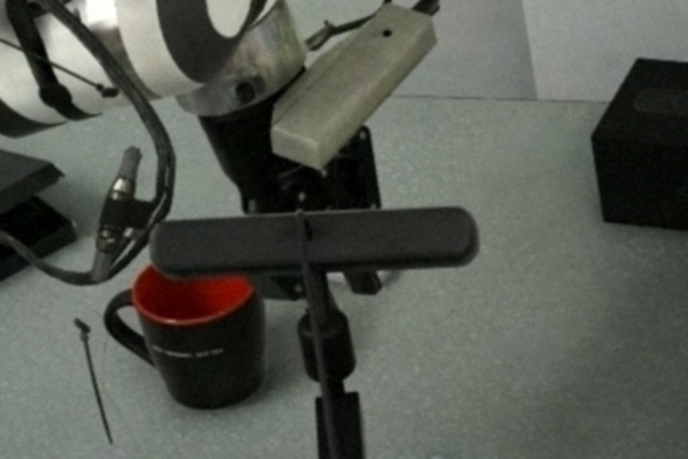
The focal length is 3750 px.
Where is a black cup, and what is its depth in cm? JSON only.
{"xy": [223, 372], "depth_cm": 254.9}
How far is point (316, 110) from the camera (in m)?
2.261
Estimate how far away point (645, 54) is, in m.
3.146
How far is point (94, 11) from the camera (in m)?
2.189
